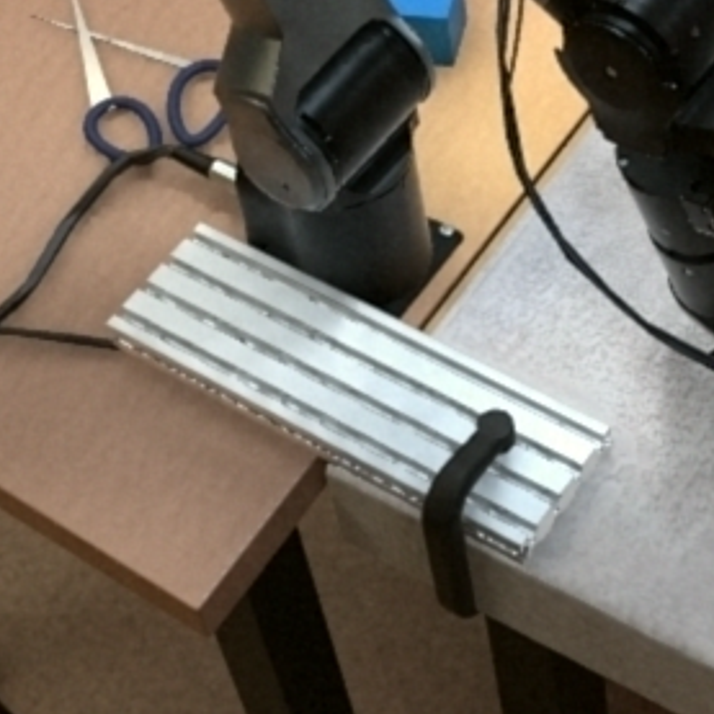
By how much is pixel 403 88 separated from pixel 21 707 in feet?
3.215

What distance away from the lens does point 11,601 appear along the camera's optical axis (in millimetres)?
1900

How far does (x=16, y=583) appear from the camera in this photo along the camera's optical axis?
75.24 inches

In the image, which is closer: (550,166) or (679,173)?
(679,173)

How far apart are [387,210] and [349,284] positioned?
5.7 centimetres

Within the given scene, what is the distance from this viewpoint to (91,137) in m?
1.194

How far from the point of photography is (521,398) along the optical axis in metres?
1.031

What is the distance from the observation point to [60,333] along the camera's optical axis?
43.71 inches

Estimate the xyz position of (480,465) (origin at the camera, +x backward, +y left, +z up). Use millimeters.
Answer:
(-987, -59, -52)

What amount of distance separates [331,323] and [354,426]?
0.067 metres

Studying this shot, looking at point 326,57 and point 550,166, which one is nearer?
point 326,57

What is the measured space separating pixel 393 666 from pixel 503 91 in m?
1.099

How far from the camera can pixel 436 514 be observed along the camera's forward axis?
98.4 centimetres

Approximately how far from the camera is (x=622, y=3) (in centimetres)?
78.0

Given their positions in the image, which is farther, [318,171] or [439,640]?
[439,640]

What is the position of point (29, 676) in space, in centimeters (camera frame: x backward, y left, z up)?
(-185.1, 28.8, -28.2)

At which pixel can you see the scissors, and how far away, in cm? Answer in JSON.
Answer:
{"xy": [88, 125], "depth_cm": 120.0}

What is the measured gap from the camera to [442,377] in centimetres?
103.9
